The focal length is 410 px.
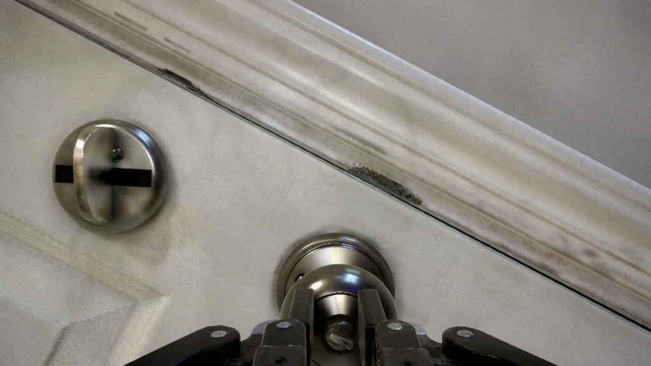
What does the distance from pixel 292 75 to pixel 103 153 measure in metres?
0.108

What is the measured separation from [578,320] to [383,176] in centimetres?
13.8

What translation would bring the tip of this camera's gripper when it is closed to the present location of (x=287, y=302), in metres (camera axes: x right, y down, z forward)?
(-0.021, -0.003, 0.009)

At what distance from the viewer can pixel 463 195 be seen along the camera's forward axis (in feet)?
0.772

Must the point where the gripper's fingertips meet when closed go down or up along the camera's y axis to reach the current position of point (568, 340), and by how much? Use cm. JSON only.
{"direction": "down", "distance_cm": 3.5}

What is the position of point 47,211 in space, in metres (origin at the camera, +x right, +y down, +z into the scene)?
(-0.156, 0.016, 0.229)

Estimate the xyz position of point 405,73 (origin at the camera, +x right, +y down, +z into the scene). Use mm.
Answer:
(45, -62, 229)

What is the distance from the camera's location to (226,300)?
231 mm

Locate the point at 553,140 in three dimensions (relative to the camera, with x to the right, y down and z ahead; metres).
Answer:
(0.129, -0.024, 0.231)

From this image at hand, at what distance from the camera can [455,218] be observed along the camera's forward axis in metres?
0.250

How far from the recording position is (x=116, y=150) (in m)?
0.217

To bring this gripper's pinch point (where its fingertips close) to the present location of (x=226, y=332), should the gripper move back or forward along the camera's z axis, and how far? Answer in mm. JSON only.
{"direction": "back", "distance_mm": 50}

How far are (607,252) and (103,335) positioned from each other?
0.296 meters

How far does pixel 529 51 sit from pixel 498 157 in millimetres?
71

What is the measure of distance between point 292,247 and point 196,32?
0.134 metres

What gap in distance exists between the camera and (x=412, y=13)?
0.245 meters

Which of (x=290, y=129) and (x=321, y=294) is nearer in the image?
(x=321, y=294)

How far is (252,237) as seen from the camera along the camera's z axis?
0.755 ft

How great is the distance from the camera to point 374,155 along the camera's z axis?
236mm

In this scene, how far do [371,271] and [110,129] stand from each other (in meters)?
0.158

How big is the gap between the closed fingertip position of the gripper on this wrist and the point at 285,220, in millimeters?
76

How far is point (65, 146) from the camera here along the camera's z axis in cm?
21.9

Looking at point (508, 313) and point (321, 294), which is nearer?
point (321, 294)

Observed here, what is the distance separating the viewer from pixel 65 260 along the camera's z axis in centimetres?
23.7
